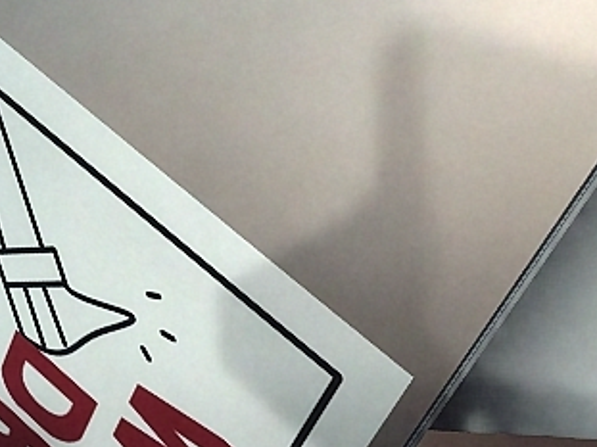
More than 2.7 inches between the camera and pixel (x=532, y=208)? yep
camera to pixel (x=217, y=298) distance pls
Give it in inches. about 5.9 inches
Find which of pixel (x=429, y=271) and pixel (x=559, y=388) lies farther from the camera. pixel (x=559, y=388)
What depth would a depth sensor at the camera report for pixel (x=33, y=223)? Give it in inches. about 6.4 inches
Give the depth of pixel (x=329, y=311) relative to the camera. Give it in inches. about 5.5 inches
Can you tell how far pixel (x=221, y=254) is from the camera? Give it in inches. about 5.7 inches
